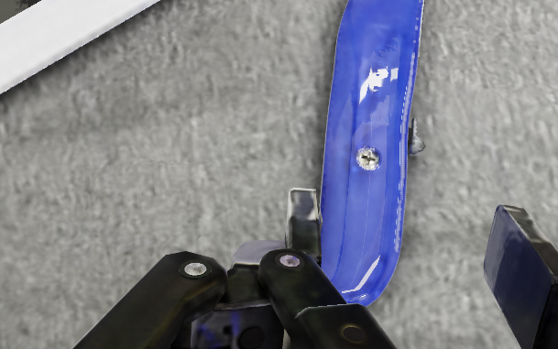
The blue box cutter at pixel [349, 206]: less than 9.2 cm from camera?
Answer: no
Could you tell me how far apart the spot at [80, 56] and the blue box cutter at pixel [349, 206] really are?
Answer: 12.3 cm
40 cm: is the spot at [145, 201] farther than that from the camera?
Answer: no
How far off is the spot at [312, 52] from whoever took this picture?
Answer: 25.4 cm
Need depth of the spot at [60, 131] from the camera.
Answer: 24.4 cm
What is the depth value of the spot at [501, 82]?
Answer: 25.3 cm
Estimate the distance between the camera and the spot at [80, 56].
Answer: 24.9 cm
